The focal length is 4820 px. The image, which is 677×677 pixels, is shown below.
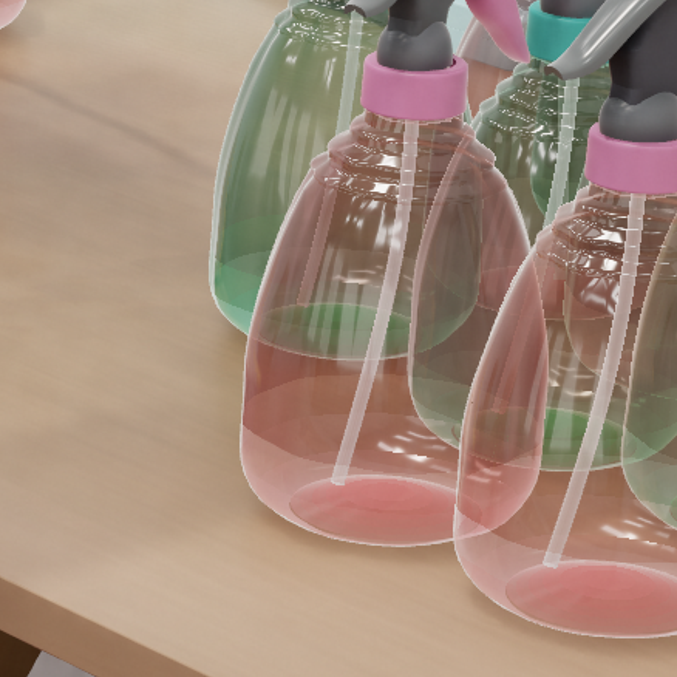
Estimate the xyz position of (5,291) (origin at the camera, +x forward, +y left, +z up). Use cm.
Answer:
(158.7, 11.0, 1.6)

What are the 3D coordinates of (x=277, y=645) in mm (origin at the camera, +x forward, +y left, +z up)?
(1303, 16, -83)

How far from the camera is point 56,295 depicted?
158.6 cm

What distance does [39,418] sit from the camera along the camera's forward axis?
146.9 cm

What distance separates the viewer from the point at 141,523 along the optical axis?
1.39 metres

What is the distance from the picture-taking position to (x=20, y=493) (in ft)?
4.61

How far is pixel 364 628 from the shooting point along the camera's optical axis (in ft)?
4.33

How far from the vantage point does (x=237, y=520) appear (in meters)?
1.39

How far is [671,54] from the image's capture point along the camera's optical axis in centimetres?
130.1

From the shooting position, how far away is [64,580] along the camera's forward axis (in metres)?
1.34

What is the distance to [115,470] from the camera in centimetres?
142.8

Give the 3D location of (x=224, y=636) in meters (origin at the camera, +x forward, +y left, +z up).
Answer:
(1.307, 0.031, -0.081)
